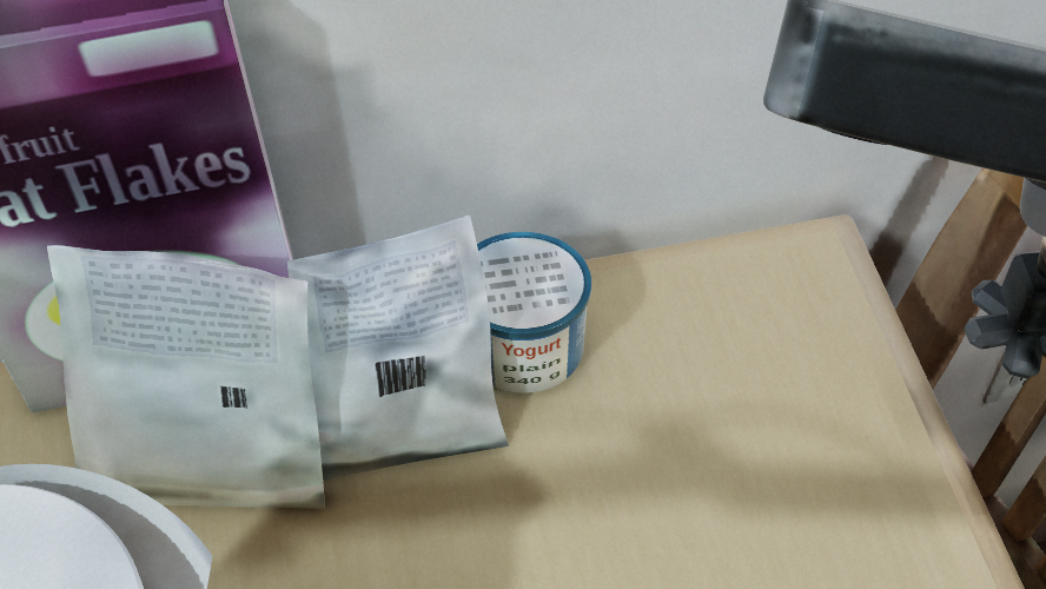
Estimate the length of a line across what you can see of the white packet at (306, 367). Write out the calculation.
True size ≈ 25.5 cm
Edges: (64, 386), (490, 354)
Size in the image = sqrt((490 - 64)^2 + (386 - 354)^2) = 427 px
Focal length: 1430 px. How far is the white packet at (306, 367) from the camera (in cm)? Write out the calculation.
Distance = focal length * true size / size in the image = 1430 * 25.5 / 427 = 85.4 cm
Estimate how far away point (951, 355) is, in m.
1.187
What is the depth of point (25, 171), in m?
0.793
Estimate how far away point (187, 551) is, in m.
0.614
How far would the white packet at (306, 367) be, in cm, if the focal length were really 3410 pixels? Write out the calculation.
Distance = focal length * true size / size in the image = 3410 * 25.5 / 427 = 203.6 cm
